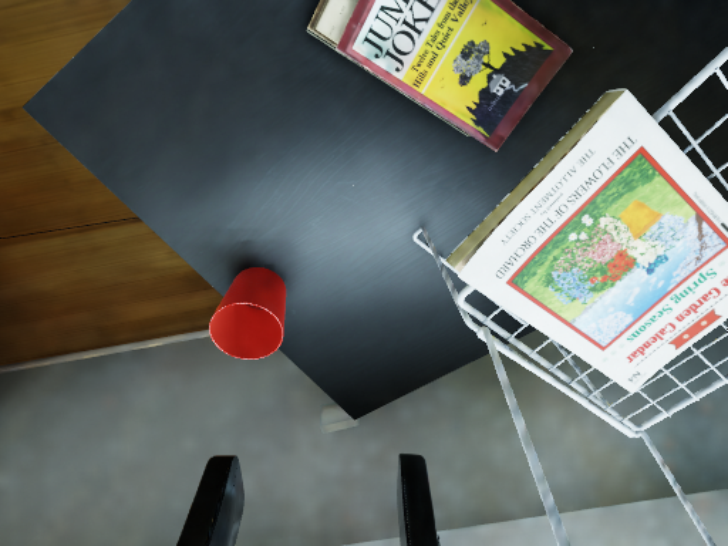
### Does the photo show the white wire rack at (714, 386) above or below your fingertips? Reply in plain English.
In the photo, the white wire rack at (714, 386) is above the fingertips.

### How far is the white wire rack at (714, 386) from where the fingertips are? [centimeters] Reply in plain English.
The distance separating the white wire rack at (714, 386) from the fingertips is 39.9 centimetres.

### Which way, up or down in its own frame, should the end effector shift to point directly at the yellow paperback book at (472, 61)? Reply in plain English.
In the gripper's frame, pointing straight at the yellow paperback book at (472, 61) requires the gripper to move up.

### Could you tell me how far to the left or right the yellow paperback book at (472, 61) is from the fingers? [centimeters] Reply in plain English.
Relative to the jaws, the side-to-side position of the yellow paperback book at (472, 61) is 10.7 centimetres right.

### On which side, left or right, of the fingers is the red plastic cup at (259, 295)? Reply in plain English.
To grasp the red plastic cup, the jaws have to slide left.

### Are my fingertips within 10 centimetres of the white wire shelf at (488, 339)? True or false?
false

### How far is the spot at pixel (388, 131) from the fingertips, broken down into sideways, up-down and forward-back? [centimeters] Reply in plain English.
Your fingertips get to the spot at pixel (388, 131) if you move the hand 3.7 centimetres right, 3.5 centimetres up and 35.3 centimetres forward.

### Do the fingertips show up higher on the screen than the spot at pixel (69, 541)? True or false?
True.

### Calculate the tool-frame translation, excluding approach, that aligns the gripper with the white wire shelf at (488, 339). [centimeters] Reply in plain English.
The sideways and vertical offset from the gripper's axis to the white wire shelf at (488, 339) is 9.7 centimetres right and 6.8 centimetres down.

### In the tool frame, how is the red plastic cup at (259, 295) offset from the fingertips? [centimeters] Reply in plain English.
The TCP reaches the red plastic cup at (259, 295) after a tool-frame translation of 9.7 centimetres left, 11.7 centimetres down and 28.7 centimetres forward.

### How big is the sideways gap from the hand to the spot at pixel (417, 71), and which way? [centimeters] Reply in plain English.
The lateral move that lines the hand up with the spot at pixel (417, 71) is 5.9 centimetres right.

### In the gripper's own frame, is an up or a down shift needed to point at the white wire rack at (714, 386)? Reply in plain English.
To aim directly at the white wire rack at (714, 386), the end effector must shift, in its own frame, down.

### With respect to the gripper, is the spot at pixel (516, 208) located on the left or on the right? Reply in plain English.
In this image, the spot at pixel (516, 208) sits on the gripper's right.

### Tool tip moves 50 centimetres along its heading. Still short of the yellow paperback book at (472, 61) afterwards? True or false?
false

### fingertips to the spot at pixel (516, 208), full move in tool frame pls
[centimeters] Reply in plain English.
In gripper coordinates, the offset from the fingertips to the spot at pixel (516, 208) is 10.1 centimetres right, 2.4 centimetres up and 15.2 centimetres forward.

